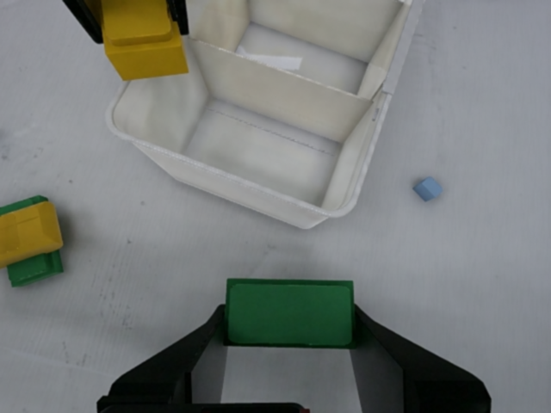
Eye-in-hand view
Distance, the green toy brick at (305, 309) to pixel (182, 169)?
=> 115 millimeters
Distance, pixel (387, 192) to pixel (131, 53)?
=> 211 millimeters
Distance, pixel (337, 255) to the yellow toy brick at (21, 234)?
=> 230 millimeters
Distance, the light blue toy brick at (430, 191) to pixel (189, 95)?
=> 208 millimeters
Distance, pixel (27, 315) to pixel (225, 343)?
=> 184 millimeters
